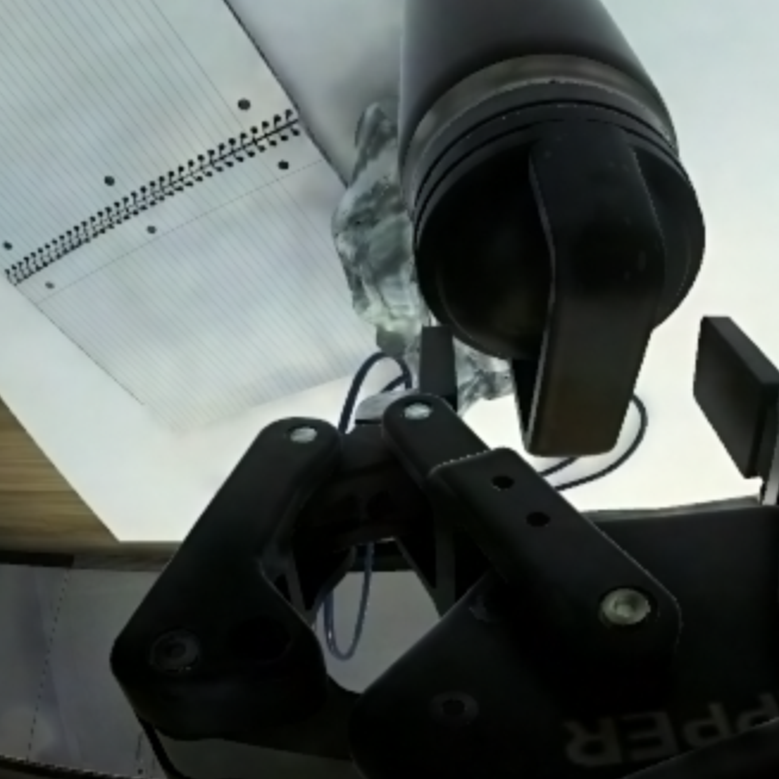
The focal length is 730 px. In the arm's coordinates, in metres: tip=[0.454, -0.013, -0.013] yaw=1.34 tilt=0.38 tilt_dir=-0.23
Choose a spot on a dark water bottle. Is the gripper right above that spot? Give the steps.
Dark water bottle: pixel (475, 20)
Where the gripper would land: (566, 316)
Offset right in the image ≈ -0.018 m
Offset up in the image ≈ 0.044 m
Image right, in the arm's axes = (cos(yaw), sin(yaw)) = (cos(1.34), sin(1.34)) = (0.229, 0.973)
Image up, in the arm's axes = (-sin(yaw), cos(yaw)) = (-0.973, 0.229)
Move = offset right × image right + offset up × image up = -0.018 × (0.229, 0.973) + 0.044 × (-0.973, 0.229) = (-0.047, -0.007) m
Target = tip + move = (0.454, -0.013) + (-0.047, -0.007) = (0.407, -0.020) m
Distance to move = √((-0.047)² + (-0.007)²) = 0.048 m
Lined up (within 0.02 m)? 0.048 ≥ 0.02, so no
